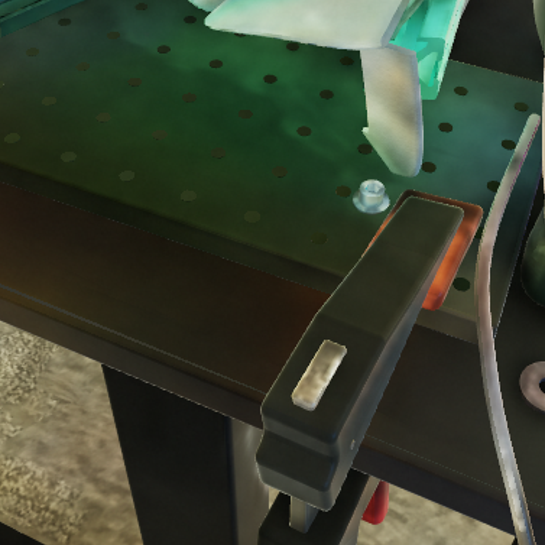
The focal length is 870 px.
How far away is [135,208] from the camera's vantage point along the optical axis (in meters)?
0.314

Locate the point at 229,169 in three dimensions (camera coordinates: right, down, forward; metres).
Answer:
(-0.016, -0.039, 0.325)

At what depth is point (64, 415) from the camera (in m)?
1.127

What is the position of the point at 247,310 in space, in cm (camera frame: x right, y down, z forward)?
(-0.8, 1.2, 29.9)

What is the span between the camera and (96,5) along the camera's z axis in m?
0.398

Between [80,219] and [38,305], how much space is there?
4.2 centimetres

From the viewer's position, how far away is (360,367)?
22.5cm

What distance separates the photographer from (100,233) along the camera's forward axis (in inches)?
12.67

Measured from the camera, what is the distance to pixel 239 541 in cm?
56.6

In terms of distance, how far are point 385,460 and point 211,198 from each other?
0.367 feet

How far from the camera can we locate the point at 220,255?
0.312 metres

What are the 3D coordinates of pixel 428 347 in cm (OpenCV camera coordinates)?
(5.2, 2.5, 28.8)

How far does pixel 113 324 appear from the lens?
0.968ft

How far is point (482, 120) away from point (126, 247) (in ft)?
0.492

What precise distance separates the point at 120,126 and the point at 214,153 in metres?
0.041

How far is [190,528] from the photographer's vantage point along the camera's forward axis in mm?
577
